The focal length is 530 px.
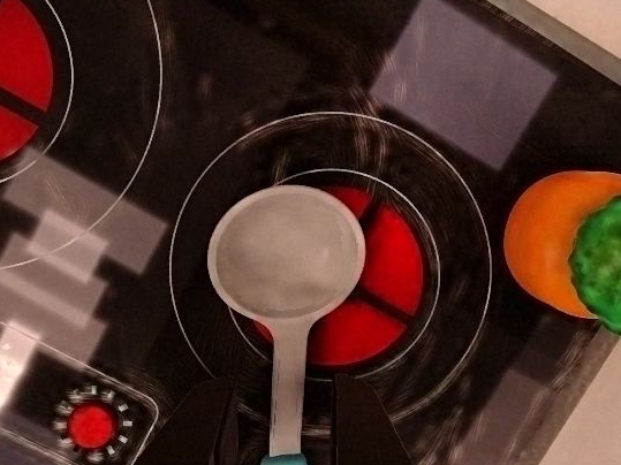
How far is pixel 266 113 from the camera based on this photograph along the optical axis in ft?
0.465

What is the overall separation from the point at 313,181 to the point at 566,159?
70 millimetres

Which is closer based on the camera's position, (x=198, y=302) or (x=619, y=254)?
(x=619, y=254)

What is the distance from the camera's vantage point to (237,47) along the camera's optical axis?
0.140 metres

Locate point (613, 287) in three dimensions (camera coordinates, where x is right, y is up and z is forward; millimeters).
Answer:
(59, -11, 101)

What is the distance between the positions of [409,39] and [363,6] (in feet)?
0.049

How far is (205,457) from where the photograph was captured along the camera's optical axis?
0.349ft

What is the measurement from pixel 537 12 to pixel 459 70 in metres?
0.026

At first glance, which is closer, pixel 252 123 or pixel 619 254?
pixel 619 254

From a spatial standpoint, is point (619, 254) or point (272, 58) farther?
point (272, 58)

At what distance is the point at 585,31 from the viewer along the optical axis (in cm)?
14.3

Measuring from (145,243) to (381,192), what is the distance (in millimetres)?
67

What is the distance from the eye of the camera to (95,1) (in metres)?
0.139

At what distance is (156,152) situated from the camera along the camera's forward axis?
14.3 centimetres

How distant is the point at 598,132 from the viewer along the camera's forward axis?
0.142 meters

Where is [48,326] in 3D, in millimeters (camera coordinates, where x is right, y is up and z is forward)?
(-73, -26, 149)

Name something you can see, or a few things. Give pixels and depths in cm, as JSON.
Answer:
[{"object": "toy carrot", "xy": [580, 239], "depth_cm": 10.7}, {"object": "grey ladle spoon", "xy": [257, 268], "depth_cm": 14.0}]

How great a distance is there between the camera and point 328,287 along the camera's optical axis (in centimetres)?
14.0
